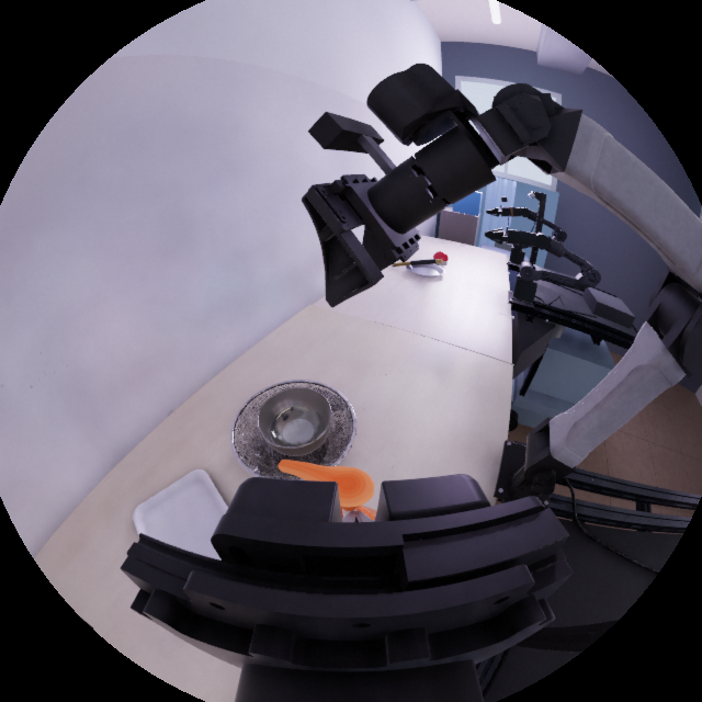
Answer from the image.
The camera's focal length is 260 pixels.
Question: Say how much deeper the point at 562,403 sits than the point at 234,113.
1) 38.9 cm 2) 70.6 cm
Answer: 2

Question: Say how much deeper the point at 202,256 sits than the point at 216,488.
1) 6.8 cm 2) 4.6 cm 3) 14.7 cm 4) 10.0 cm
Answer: 4

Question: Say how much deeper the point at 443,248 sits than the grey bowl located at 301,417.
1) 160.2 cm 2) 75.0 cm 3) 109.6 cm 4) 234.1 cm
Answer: 3

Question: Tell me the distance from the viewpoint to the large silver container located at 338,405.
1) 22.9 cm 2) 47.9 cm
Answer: 2

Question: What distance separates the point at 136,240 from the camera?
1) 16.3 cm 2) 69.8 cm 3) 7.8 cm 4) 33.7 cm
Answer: 4

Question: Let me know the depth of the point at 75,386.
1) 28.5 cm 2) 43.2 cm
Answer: 1

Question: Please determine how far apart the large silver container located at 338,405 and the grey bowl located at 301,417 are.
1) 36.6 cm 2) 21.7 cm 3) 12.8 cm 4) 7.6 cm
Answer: 4

